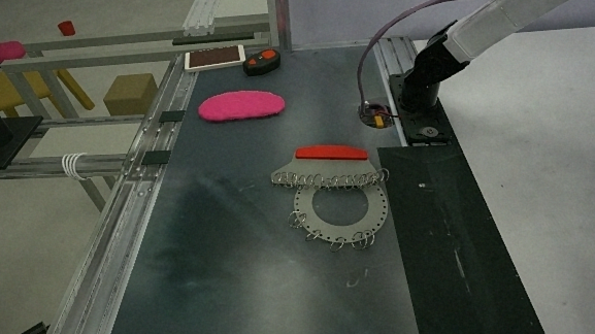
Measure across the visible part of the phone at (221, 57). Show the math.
Actual span ≈ 14.8 cm
Opposite edges: (184, 63), (244, 54)
Span in pixels = √((244 - 184)² + (63 - 54)²) = 61 px
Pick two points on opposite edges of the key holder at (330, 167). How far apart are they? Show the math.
Actual span ≈ 17.2 cm
Opposite edges: (279, 168), (385, 168)
Span in pixels = 385 - 279 = 106 px
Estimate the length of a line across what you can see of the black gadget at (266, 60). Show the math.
Actual span ≈ 9.1 cm
Opposite edges: (243, 70), (280, 55)
Span in pixels = √((280 - 243)² + (70 - 55)²) = 40 px
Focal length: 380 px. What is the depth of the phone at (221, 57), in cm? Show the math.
Depth = focal length · actual span / span in pixels = 380 · 14.8 / 61 = 92.2 cm
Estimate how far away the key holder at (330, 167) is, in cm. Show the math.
Depth = focal length · actual span / span in pixels = 380 · 17.2 / 106 = 61.7 cm
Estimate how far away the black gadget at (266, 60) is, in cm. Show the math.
Depth = focal length · actual span / span in pixels = 380 · 9.1 / 40 = 86.5 cm
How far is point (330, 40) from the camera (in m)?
0.957
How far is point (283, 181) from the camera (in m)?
0.617
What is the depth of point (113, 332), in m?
0.476
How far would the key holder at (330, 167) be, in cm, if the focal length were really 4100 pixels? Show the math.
Depth = focal length · actual span / span in pixels = 4100 · 17.2 / 106 = 665.3 cm
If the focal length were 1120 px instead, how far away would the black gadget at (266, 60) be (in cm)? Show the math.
Depth = focal length · actual span / span in pixels = 1120 · 9.1 / 40 = 254.8 cm
